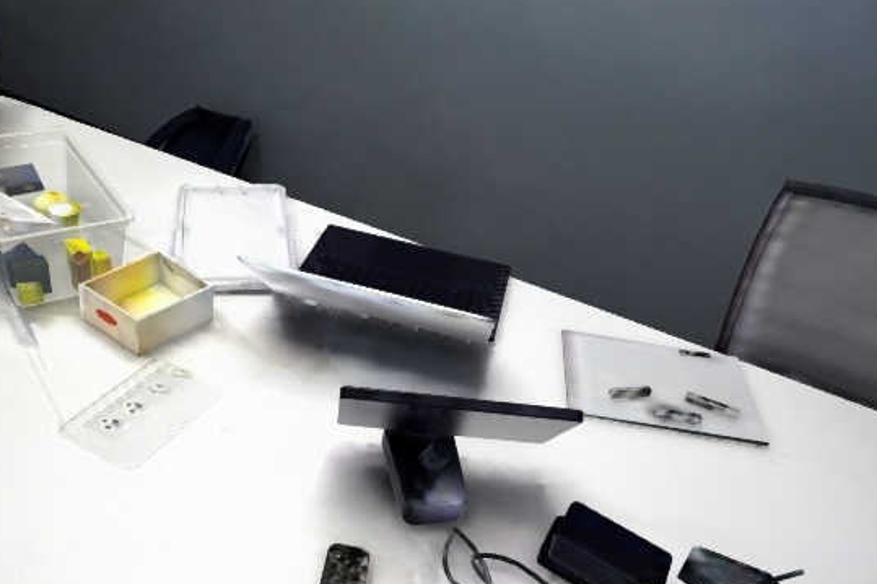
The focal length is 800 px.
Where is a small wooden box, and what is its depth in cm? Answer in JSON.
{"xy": [126, 306], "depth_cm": 115.8}
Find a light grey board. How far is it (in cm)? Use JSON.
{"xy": [672, 373], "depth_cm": 123.5}
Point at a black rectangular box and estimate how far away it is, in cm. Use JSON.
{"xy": [593, 566], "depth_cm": 84.4}
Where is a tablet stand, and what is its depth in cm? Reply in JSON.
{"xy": [420, 459], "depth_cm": 94.6}
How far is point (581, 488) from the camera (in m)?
1.013
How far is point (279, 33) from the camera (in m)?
2.646
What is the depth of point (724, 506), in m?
1.027
